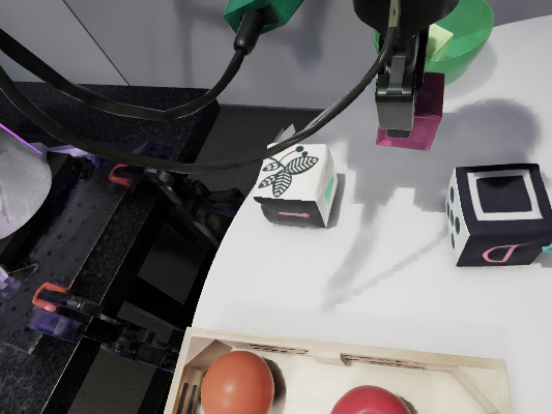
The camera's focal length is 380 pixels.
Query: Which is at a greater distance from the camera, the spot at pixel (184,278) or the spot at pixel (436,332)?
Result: the spot at pixel (184,278)
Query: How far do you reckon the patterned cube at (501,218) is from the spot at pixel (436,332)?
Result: 13.2 cm
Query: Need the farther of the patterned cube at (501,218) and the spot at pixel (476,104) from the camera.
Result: the spot at pixel (476,104)
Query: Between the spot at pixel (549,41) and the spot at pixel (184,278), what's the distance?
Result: 120.6 cm
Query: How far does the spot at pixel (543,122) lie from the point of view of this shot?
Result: 46.8 cm
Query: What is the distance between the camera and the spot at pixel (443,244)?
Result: 42.5 cm
